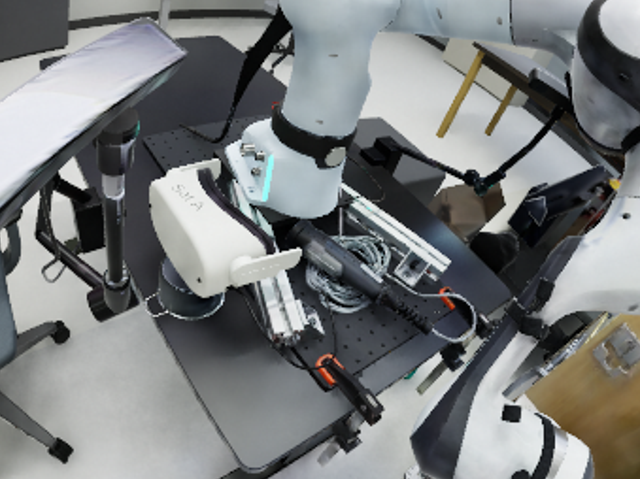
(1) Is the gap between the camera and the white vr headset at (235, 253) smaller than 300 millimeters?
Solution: Nope
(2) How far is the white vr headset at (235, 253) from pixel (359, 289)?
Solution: 221 millimeters
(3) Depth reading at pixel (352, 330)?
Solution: 581 millimeters
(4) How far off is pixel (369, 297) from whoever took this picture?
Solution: 600 millimeters
